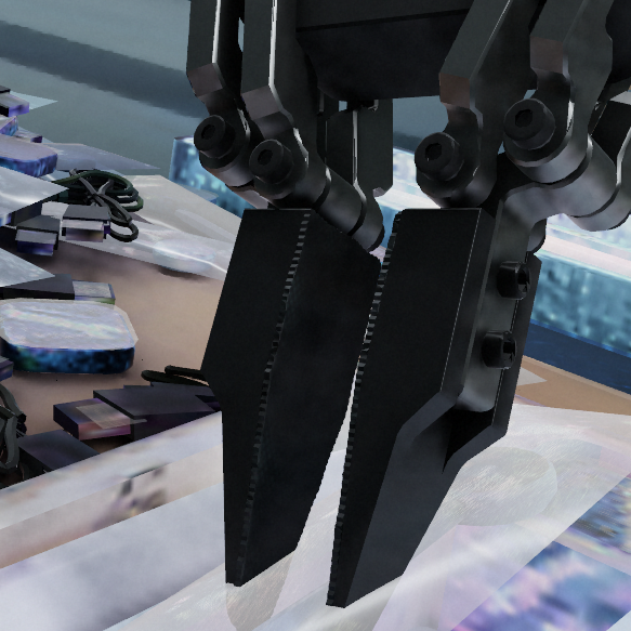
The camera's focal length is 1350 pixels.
[request] distance the black cord at 49,458 and the small case at 54,337
a. 32 mm
b. 49 mm
c. 20 mm
d. 77 mm
[reply] d.
[request] distance the surface at 494,380 and the surface at 456,22
a. 32 mm
b. 133 mm
c. 83 mm
d. 52 mm
[reply] d.
[request] distance the surface at 468,152 and the surface at 394,541
a. 110 mm
b. 53 mm
[reply] b.
[request] distance the surface at 444,94 and the surface at 68,79
a. 2174 mm
b. 1251 mm
c. 720 mm
d. 414 mm
[reply] c.
[request] The black cord at 49,458 and the small case at 54,337: which is further from the camera?
a. the black cord
b. the small case
[reply] b.
[request] Of the surface at 456,22 and the surface at 162,112, which lies nearer to the camera?
a. the surface at 162,112
b. the surface at 456,22
[reply] b.
[request] Give me the range from the camera to the surface at 444,94.
a. 274 mm
b. 182 mm
c. 412 mm
d. 620 mm
[reply] b.
